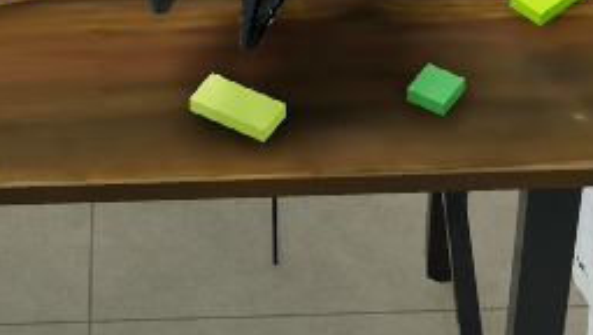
From the viewpoint of this photo, the spot at x=217, y=240 is 2.42 meters away.
The depth of the lime rectangular block at x=219, y=94 is 1.51 meters.
The spot at x=33, y=26 appears at a camera distance of 1.57 meters.
